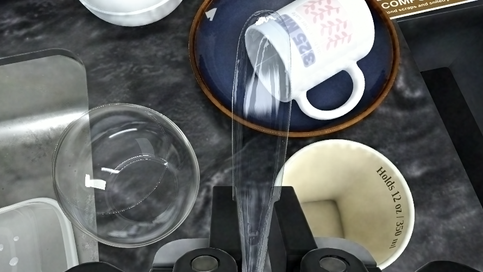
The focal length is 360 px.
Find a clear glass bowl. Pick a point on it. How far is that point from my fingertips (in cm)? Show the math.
Where the fingertips would meet: pixel (252, 217), depth ≈ 11.3 cm
Clear glass bowl: pixel (123, 203), depth ≈ 35.7 cm
Forward = object depth - fingertip depth = 35.7 - 11.3 = 24.4 cm
Right of the fingertips ≈ -10.9 cm
Down from the fingertips ≈ 2.7 cm
Distance = √(forward² + right² + down²) = √(24.4² + (-10.9)² + 2.7²) = 26.9 cm
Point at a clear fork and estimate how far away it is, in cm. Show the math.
Position in the image: (259, 128)
Opposite edges: (232, 161), (285, 161)
Span in pixels = 285 - 232 = 53 px
Real span ≈ 1.3 cm
Depth = focal length · real span / span in pixels = 360 · 1.3 / 53 = 8.8 cm
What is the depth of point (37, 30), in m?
0.441
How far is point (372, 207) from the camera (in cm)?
28.7
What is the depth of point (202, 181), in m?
0.365
